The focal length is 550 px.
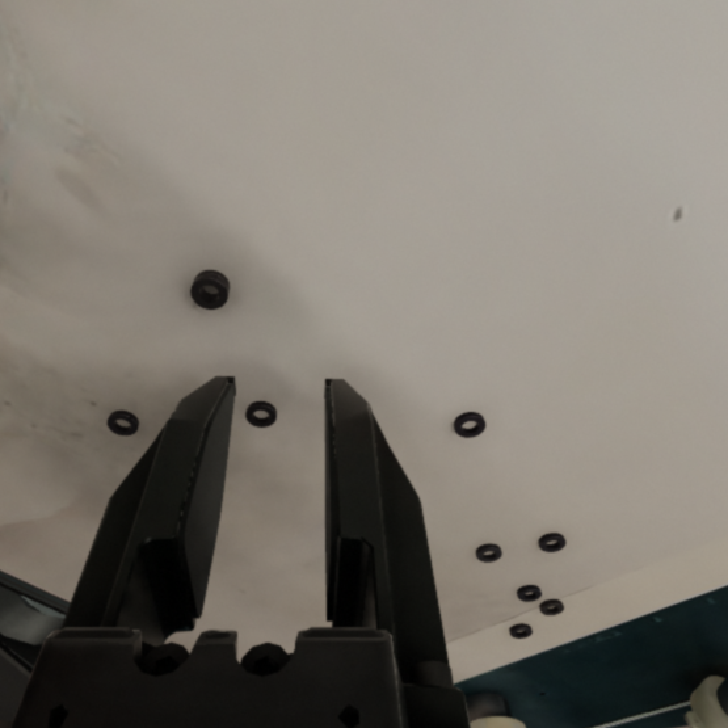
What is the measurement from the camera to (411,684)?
0.069 m

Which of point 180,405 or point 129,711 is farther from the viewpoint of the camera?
point 180,405

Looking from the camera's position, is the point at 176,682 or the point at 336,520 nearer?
the point at 176,682

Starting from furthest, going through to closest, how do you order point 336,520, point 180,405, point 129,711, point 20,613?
1. point 20,613
2. point 180,405
3. point 336,520
4. point 129,711

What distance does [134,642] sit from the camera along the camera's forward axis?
5.5cm

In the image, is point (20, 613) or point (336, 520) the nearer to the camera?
point (336, 520)

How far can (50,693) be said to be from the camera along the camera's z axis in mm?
50

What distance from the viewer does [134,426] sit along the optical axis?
0.541 feet

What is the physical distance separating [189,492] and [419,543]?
0.039 meters

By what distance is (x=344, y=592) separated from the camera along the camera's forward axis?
9.3 centimetres

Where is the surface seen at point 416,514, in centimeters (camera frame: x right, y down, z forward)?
(0.8, 2.5, 9.7)

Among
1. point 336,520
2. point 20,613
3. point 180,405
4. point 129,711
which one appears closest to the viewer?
point 129,711

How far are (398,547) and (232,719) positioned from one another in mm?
45

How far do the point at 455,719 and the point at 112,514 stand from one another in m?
0.061

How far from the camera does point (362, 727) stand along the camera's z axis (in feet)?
0.166

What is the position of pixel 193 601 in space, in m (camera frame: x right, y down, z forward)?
(-0.030, 0.041, 0.096)

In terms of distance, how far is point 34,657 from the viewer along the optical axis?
1.051 feet

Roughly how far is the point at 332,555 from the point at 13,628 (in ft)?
1.042

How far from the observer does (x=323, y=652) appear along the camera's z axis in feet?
0.181

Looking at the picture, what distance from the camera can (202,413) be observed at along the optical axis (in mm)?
106

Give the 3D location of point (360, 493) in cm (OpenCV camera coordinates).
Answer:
(-0.1, 2.1, 9.1)

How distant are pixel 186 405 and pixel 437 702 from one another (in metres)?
0.069
